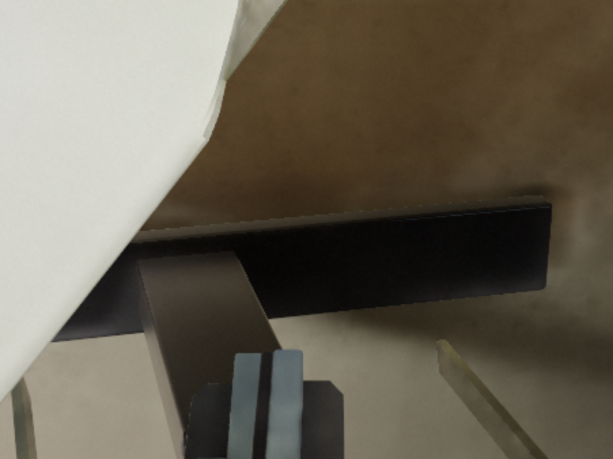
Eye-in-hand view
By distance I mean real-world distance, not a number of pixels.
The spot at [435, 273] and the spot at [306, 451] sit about 839 mm from each other.
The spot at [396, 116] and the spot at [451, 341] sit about 233 mm from each other.
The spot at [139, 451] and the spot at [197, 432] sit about 966 mm from each other.
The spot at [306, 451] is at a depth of 184 mm.
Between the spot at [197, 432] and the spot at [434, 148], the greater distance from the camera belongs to the spot at [434, 148].
